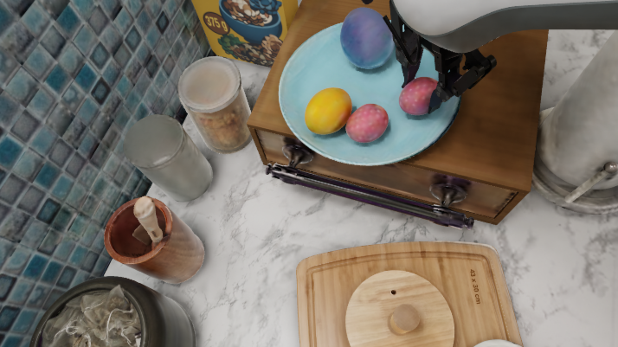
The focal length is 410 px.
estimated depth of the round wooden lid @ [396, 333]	54.8 centimeters.
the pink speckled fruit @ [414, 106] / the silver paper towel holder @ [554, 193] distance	28.7 centimeters.
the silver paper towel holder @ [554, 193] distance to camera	64.6 centimeters.
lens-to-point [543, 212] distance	64.9 centimeters.
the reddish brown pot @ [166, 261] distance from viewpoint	54.7 centimeters.
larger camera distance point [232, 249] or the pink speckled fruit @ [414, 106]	Point [232, 249].
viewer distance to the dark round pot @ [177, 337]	53.4 centimeters.
